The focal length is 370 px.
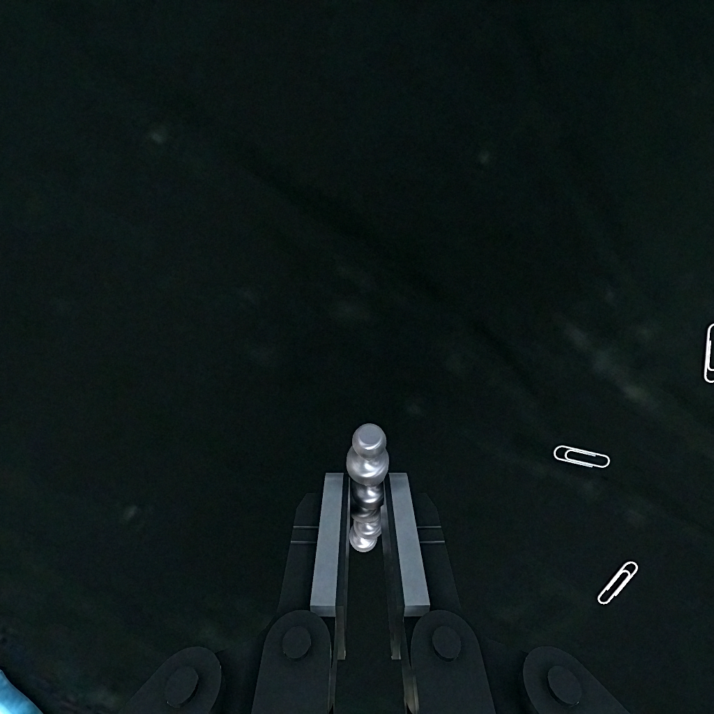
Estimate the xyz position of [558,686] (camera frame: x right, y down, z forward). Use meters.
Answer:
(0.033, 0.053, 0.060)

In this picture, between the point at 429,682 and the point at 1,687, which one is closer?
the point at 429,682

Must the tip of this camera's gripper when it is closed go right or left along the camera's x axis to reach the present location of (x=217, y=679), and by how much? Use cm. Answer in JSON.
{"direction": "left", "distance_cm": 2.6}

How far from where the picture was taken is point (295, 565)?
85mm

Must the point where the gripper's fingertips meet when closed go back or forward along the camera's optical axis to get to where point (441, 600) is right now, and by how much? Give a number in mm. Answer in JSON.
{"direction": "back", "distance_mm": 27}

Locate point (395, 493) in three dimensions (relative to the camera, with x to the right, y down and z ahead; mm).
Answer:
(10, 36, 98)

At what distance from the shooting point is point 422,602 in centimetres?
7.4

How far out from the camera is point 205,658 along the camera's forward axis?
6.5 centimetres

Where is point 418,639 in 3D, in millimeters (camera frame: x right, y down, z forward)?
(11, 51, 68)

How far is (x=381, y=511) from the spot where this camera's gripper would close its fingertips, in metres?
0.007

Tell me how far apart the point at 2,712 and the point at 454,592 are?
0.27 m

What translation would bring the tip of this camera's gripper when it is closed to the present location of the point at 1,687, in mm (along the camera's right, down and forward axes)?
(-194, 133, 95)

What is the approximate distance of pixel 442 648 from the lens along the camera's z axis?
0.07m

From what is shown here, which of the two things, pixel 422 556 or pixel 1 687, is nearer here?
pixel 422 556

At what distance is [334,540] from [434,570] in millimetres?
23

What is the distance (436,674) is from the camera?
0.06m

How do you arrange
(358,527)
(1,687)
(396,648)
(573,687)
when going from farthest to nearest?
1. (1,687)
2. (358,527)
3. (396,648)
4. (573,687)

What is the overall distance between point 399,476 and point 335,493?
0.060 feet

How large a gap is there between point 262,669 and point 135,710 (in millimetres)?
20

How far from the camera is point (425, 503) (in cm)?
10.0

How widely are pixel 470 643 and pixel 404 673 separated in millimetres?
19

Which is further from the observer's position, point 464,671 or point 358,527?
point 358,527

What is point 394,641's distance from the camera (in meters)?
0.08

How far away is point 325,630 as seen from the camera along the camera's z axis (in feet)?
0.23

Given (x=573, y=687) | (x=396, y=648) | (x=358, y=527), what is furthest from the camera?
(x=358, y=527)

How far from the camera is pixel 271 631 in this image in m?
0.07
